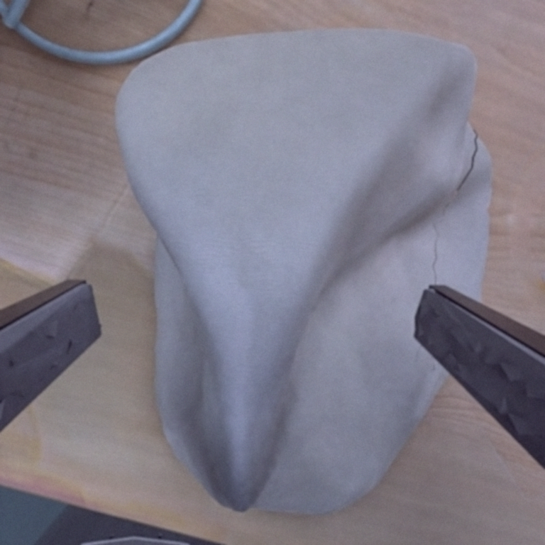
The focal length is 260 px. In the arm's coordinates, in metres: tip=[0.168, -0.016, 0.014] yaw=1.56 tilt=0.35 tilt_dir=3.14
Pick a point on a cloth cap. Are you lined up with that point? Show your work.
Cloth cap: pixel (326, 321)
Where the gripper would land: (260, 291)
Error right in the image ≈ 0.031 m
Error up in the image ≈ -0.012 m
Image right, in the arm's axes = (cos(yaw), sin(yaw)) = (cos(1.56), sin(1.56)) = (0.011, 1.000)
Image up, in the arm's axes = (-sin(yaw), cos(yaw)) = (-1.000, 0.011)
Move = error right × image right + error up × image up = 0.031 × (0.011, 1.000) + (-0.012) × (-1.000, 0.011) = (0.012, 0.031) m
New position = tip + move = (0.168, -0.016) + (0.012, 0.031) = (0.180, 0.015) m
Length of the move = √(0.012² + 0.031²) = 0.033 m
Lined up (within 0.02 m)? 0.033 ≥ 0.02, so no
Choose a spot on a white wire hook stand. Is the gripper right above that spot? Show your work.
White wire hook stand: pixel (19, 6)
Where the gripper would land: (260, 291)
Error right in the image ≈ -0.144 m
Error up in the image ≈ 0.163 m
Image right, in the arm's axes = (cos(yaw), sin(yaw)) = (cos(1.56), sin(1.56)) = (0.011, 1.000)
Image up, in the arm's axes = (-sin(yaw), cos(yaw)) = (-1.000, 0.011)
Move = error right × image right + error up × image up = -0.144 × (0.011, 1.000) + 0.163 × (-1.000, 0.011) = (-0.165, -0.142) m
New position = tip + move = (0.168, -0.016) + (-0.165, -0.142) = (0.003, -0.158) m
Length of the move = √((-0.165)² + (-0.142)²) = 0.218 m
Lined up (within 0.02 m)? 0.218 ≥ 0.02, so no
